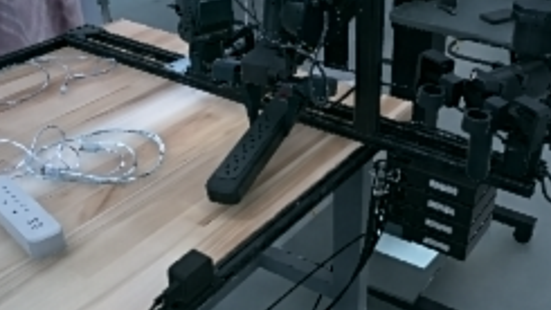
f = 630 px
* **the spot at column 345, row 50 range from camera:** 291 centimeters.
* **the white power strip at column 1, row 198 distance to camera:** 91 centimeters.
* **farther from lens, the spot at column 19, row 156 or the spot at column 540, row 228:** The spot at column 540, row 228.
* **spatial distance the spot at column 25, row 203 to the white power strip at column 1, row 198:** 4 centimeters.
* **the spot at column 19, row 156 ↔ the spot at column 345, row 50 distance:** 203 centimeters.
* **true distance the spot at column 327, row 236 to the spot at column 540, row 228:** 76 centimeters.
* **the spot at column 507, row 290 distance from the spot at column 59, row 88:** 130 centimeters.
